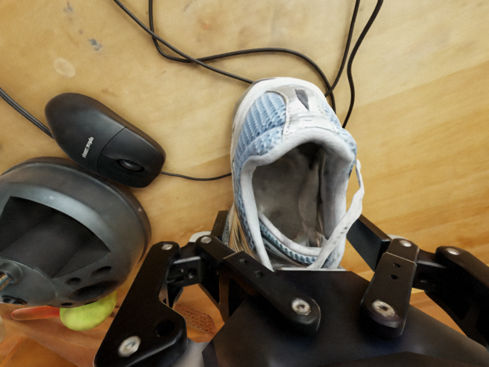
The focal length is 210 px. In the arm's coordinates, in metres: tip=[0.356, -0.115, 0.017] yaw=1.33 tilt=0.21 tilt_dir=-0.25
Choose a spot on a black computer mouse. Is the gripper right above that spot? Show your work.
Black computer mouse: pixel (77, 115)
Going straight down, the gripper lands at: (278, 188)
Offset right in the picture ~ -0.168 m
Offset up in the picture ~ 0.067 m
Picture right, in the arm's axes = (cos(yaw), sin(yaw)) = (cos(1.33), sin(1.33)) = (0.238, 0.971)
Picture up, in the arm's axes = (-sin(yaw), cos(yaw)) = (-0.971, 0.238)
Move = offset right * picture right + offset up * picture up = -0.168 * (0.238, 0.971) + 0.067 * (-0.971, 0.238) = (-0.105, -0.147) m
New position = tip + move = (0.356, -0.115) + (-0.105, -0.147) = (0.251, -0.262) m
Distance to move = sqrt((-0.105)**2 + (-0.147)**2) = 0.181 m
Lined up (within 0.02 m)? 0.181 >= 0.02, so no
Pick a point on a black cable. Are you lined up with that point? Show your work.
Black cable: pixel (171, 47)
Going straight down, the gripper lands at: (278, 188)
Offset right in the picture ~ -0.090 m
Offset up in the picture ~ 0.115 m
Picture right, in the arm's axes = (cos(yaw), sin(yaw)) = (cos(1.33), sin(1.33)) = (0.238, 0.971)
Picture up, in the arm's axes = (-sin(yaw), cos(yaw)) = (-0.971, 0.238)
Move = offset right * picture right + offset up * picture up = -0.090 * (0.238, 0.971) + 0.115 * (-0.971, 0.238) = (-0.133, -0.060) m
New position = tip + move = (0.356, -0.115) + (-0.133, -0.060) = (0.223, -0.175) m
Distance to move = sqrt((-0.133)**2 + (-0.060)**2) = 0.146 m
Lined up (within 0.02 m)? 0.146 >= 0.02, so no
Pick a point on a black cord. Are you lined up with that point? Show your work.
Black cord: pixel (19, 108)
Going straight down, the gripper lands at: (278, 188)
Offset right in the picture ~ -0.226 m
Offset up in the picture ~ 0.070 m
Picture right, in the arm's axes = (cos(yaw), sin(yaw)) = (cos(1.33), sin(1.33)) = (0.238, 0.971)
Picture up, in the arm's axes = (-sin(yaw), cos(yaw)) = (-0.971, 0.238)
Move = offset right * picture right + offset up * picture up = -0.226 * (0.238, 0.971) + 0.070 * (-0.971, 0.238) = (-0.122, -0.203) m
New position = tip + move = (0.356, -0.115) + (-0.122, -0.203) = (0.234, -0.318) m
Distance to move = sqrt((-0.122)**2 + (-0.203)**2) = 0.237 m
Lined up (within 0.02 m)? 0.237 >= 0.02, so no
